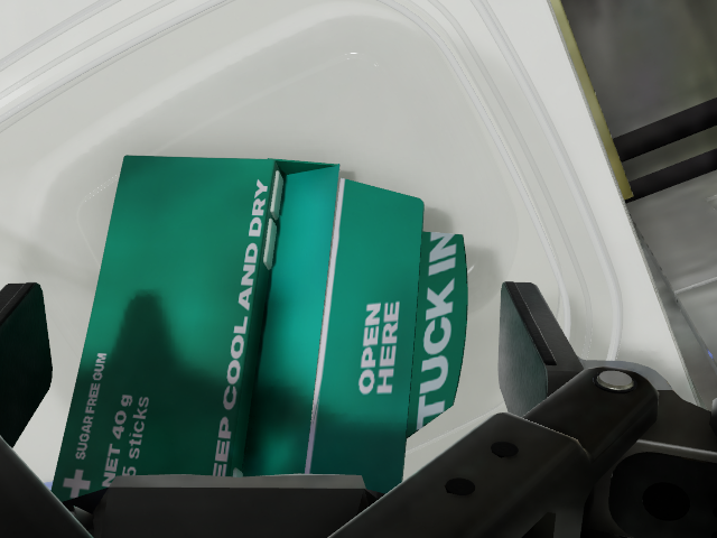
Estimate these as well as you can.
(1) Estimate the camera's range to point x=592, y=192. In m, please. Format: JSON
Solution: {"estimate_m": 0.218}
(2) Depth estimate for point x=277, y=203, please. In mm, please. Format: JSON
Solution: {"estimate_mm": 213}
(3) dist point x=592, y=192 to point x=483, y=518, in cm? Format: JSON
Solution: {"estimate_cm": 14.6}
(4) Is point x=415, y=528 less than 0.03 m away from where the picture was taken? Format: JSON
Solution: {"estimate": false}
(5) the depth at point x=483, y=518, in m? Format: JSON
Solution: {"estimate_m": 0.086}
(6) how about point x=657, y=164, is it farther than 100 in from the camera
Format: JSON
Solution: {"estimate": false}
